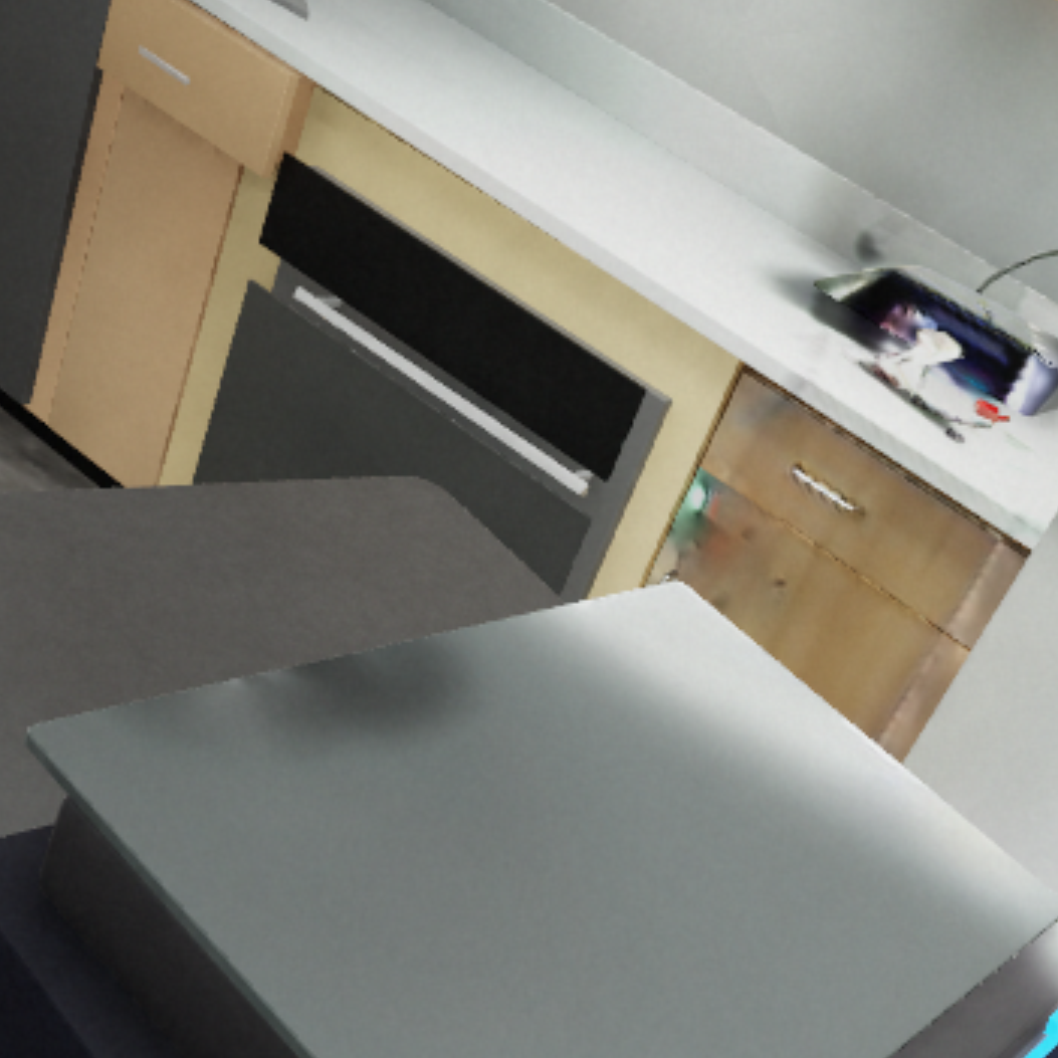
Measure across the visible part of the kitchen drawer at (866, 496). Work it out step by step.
Real size ≈ 14.0 cm
Endpoints: (830, 554), (888, 463)
Apparent size = √((888 - 830)² + (554 - 463)²) = 108 px
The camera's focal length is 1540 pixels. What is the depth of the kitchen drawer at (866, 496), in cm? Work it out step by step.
Depth = focal length × real size / apparent size = 1540 × 14.0 / 108 = 199.6 cm
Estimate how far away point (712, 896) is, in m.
0.548
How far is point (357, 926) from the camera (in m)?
0.458
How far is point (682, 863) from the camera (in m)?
0.556
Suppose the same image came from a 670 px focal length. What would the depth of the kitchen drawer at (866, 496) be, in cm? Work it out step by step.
Depth = focal length × real size / apparent size = 670 × 14.0 / 108 = 86.9 cm
